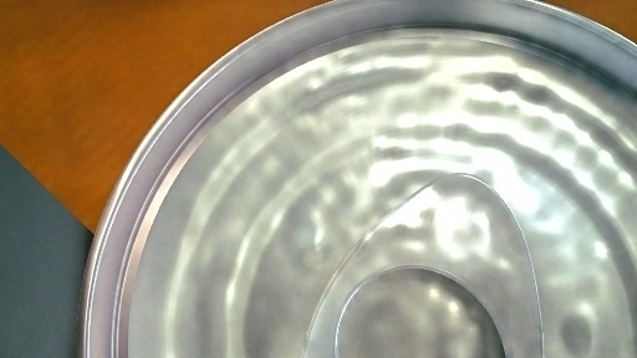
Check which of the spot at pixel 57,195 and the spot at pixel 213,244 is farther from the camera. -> spot at pixel 57,195
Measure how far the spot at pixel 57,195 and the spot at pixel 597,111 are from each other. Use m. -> 0.114
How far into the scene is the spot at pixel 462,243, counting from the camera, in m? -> 0.066
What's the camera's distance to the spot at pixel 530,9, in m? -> 0.067
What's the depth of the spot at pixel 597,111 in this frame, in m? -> 0.070
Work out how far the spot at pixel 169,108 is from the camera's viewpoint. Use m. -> 0.065
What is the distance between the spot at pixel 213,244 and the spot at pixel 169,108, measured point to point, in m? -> 0.014
